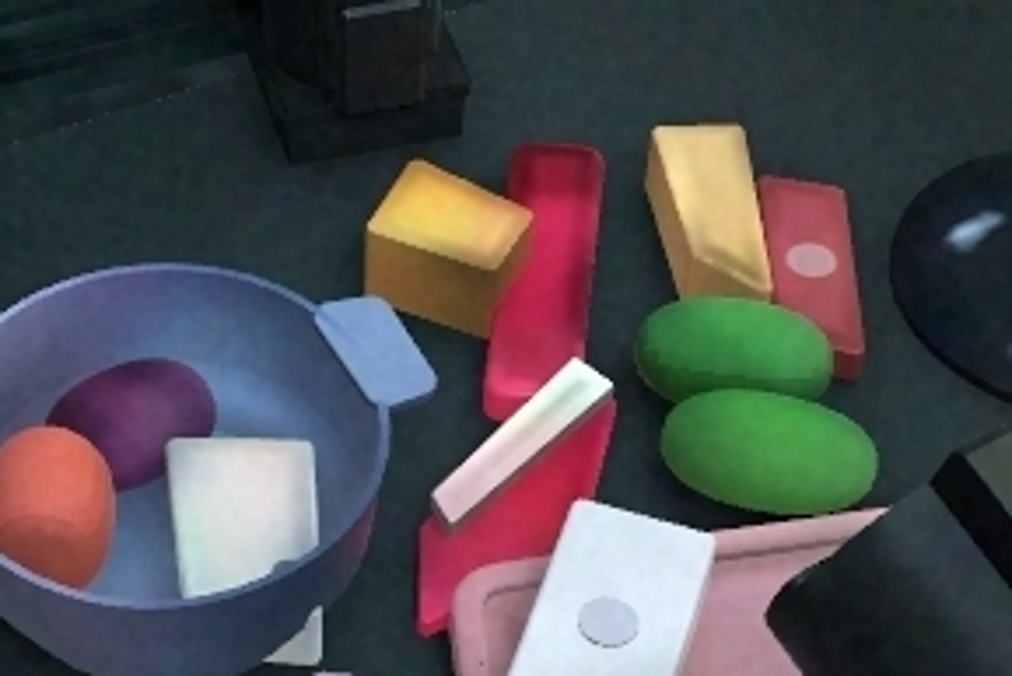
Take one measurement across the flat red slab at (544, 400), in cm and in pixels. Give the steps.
True span: about 3.8 cm
Edges: (484, 386), (612, 417)
Apparent span = sqrt((612 - 484)^2 + (417 - 386)^2) = 132 px
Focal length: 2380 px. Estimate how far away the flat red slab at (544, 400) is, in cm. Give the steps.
Distance from the camera = focal length * true span / apparent span = 2380 * 3.8 / 132 = 68.5 cm
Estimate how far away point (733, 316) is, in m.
0.683
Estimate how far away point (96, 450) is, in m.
0.643
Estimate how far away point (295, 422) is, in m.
0.681
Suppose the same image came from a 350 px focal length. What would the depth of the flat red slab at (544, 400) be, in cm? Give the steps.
Distance from the camera = focal length * true span / apparent span = 350 * 3.8 / 132 = 10.1 cm
